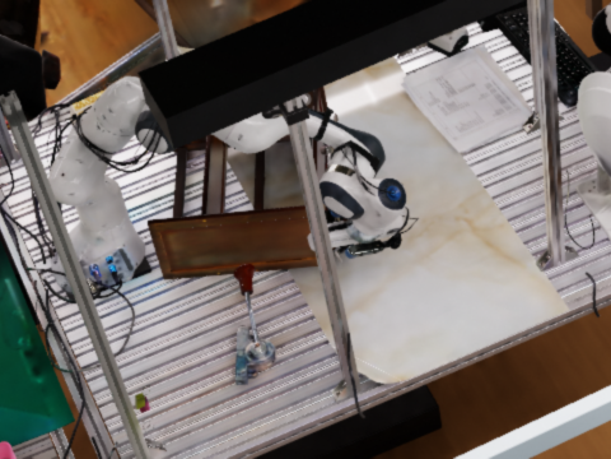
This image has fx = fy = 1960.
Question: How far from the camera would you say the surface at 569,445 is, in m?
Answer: 4.97

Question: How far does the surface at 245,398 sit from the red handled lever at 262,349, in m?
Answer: 0.12

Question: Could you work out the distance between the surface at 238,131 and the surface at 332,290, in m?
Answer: 0.38

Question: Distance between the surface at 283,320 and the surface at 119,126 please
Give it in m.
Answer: 0.61

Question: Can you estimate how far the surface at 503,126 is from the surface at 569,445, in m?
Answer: 0.86

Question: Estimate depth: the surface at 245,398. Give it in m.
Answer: 4.28

